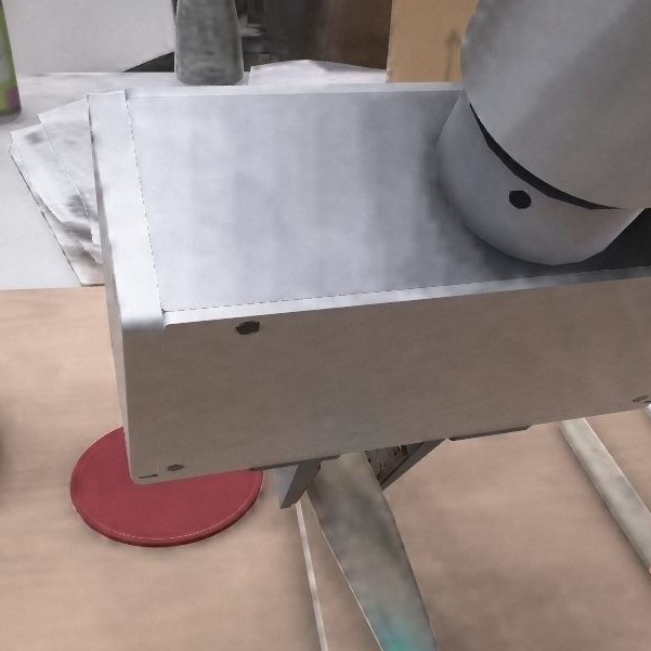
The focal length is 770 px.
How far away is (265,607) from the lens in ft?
0.954

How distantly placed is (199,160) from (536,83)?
0.053m

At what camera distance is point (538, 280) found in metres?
0.130

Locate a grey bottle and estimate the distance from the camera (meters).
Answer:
(199, 24), 0.918 meters

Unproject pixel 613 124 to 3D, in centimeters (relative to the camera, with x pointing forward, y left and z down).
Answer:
(10.0, -3.6, -2.5)

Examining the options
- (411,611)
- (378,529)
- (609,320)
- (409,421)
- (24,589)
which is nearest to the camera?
(609,320)

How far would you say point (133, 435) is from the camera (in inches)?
5.90

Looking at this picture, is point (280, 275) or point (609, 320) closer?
point (280, 275)

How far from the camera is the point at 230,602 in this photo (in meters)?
0.292

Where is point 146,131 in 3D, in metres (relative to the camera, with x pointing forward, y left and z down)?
(0.127, 0.029, -0.031)

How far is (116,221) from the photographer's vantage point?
0.118m

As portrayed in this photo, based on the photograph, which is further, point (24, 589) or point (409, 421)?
point (24, 589)

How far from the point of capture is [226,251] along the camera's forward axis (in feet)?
0.392

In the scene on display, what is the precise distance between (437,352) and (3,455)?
0.284m

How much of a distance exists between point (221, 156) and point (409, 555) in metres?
0.233

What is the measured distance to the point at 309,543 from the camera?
0.301 meters

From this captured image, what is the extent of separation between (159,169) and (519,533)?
0.263 meters

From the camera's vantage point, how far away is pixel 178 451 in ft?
0.539
